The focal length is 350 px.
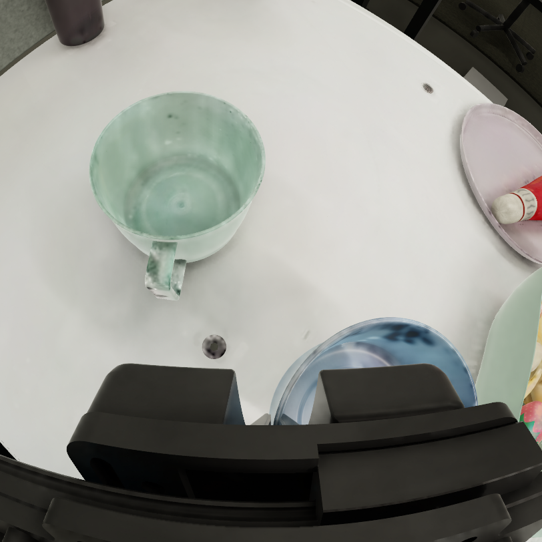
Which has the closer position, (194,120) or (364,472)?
(364,472)

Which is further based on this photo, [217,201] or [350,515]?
[217,201]

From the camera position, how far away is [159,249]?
8.61 inches

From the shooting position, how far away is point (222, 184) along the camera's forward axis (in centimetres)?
32.2

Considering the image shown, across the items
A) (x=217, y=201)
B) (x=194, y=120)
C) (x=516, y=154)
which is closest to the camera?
(x=194, y=120)

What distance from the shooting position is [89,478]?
1.50 inches

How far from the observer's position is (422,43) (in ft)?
4.43

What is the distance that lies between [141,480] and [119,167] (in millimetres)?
283

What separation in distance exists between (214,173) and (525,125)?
51.8 cm

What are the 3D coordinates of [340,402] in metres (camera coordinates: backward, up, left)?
(-0.042, -0.017, -0.009)

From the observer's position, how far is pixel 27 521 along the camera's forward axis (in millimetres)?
28

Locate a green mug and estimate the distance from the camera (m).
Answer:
[213,173], 0.323 m

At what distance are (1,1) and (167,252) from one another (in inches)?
16.00

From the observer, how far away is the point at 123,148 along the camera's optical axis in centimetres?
26.0

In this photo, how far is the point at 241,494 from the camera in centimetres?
4.1

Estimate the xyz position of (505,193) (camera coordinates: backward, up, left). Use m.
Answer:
(-0.390, 0.103, -0.319)

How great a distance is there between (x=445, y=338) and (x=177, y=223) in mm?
238

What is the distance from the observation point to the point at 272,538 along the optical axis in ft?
0.08
